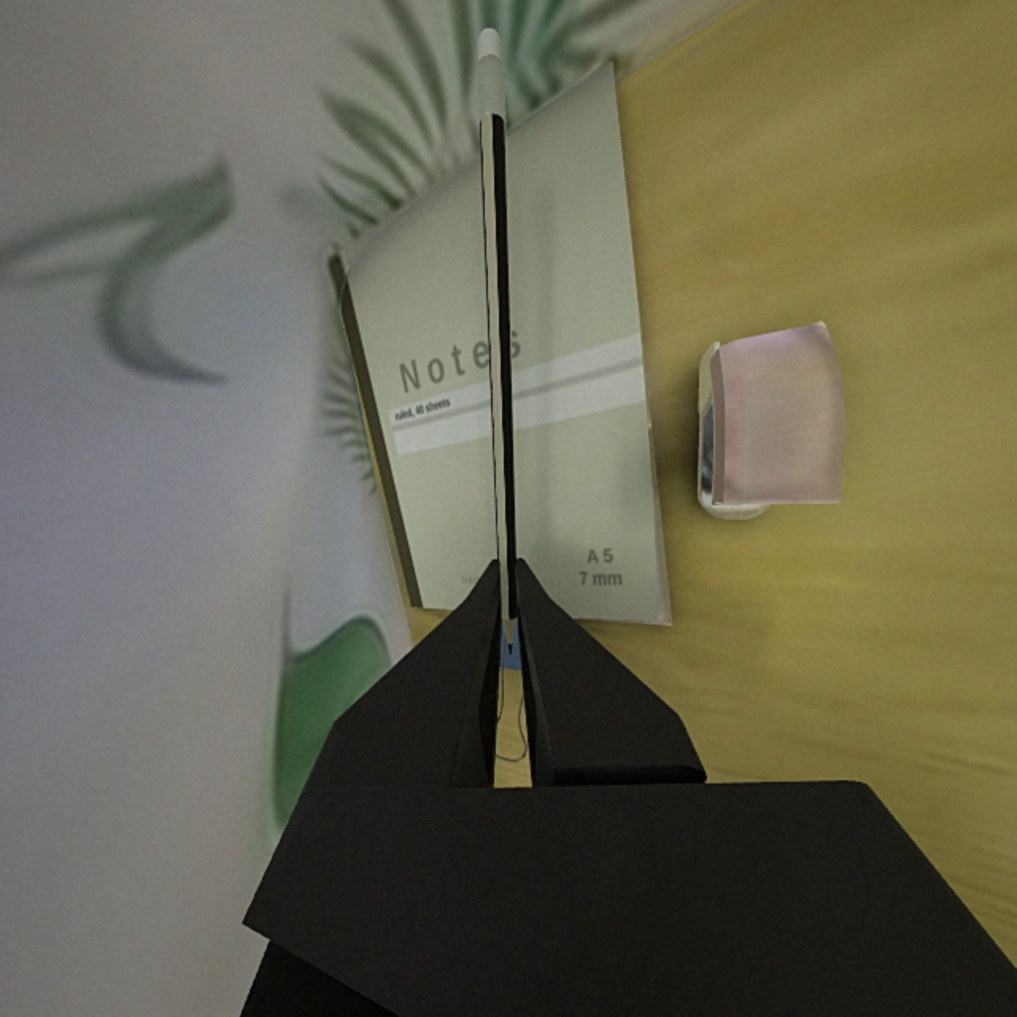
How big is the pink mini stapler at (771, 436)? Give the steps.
Physical span ≈ 4.6 cm
Opposite edges: (771, 332), (771, 503)
Span in pixels = 503 - 332 = 171 px
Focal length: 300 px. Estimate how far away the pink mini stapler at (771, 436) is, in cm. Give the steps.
Distance = focal length * physical span / span in pixels = 300 * 4.6 / 171 = 8.1 cm
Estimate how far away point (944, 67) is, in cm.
8.0
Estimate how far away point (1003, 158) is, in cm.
7.9
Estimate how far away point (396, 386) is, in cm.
16.9
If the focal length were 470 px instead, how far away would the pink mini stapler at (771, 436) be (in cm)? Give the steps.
Distance = focal length * physical span / span in pixels = 470 * 4.6 / 171 = 12.6 cm
